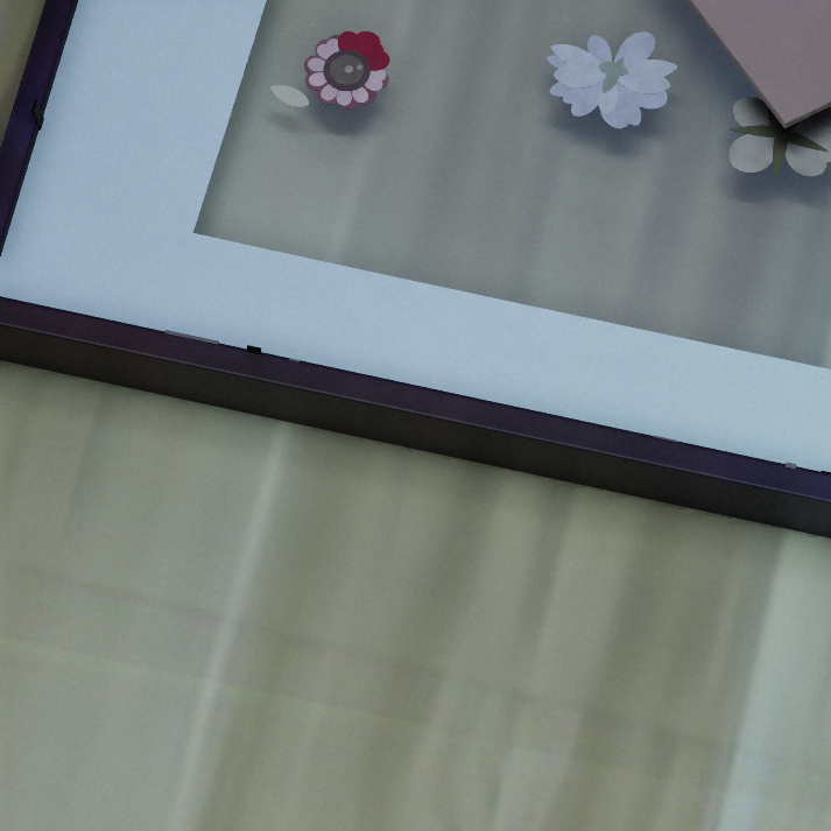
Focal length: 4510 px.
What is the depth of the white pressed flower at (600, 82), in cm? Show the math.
Real span: about 3.2 cm
Edges: (553, 85), (665, 78)
Span in the image = sqrt((665 - 553)^2 + (85 - 78)^2) = 112 px
Distance = focal length * real span / span in the image = 4510 * 3.2 / 112 = 128.9 cm
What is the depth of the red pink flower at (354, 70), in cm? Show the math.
Real span: about 2.2 cm
Edges: (305, 70), (384, 70)
Span in the image = 384 - 305 = 79 px
Distance = focal length * real span / span in the image = 4510 * 2.2 / 79 = 125.6 cm
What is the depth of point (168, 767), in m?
1.205
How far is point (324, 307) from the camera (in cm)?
124.3
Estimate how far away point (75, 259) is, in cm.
124.5
